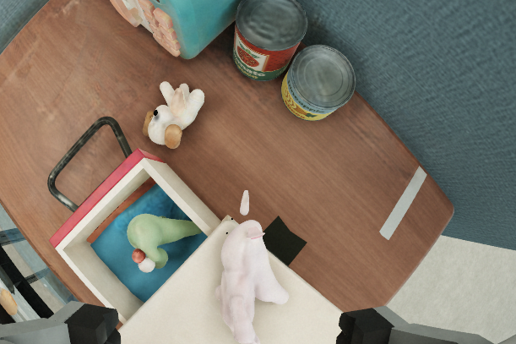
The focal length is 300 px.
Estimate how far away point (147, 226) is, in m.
0.209
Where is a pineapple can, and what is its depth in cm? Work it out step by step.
Pixel: (310, 77)
Edge pixels: (288, 68), (349, 100)
Span in the image = √((349 − 288)² + (100 − 68)²) = 69 px
Actual span ≈ 6.4 cm
Depth = focal length × actual span ÷ span in the image = 300 × 6.4 ÷ 69 = 27.8 cm
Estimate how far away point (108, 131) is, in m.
0.305
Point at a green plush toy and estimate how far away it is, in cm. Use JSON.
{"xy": [158, 231], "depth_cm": 21.4}
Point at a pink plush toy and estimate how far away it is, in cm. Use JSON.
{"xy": [237, 306], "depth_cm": 16.8}
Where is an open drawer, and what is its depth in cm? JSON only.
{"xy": [98, 272], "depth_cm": 23.0}
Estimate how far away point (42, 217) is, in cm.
29.3
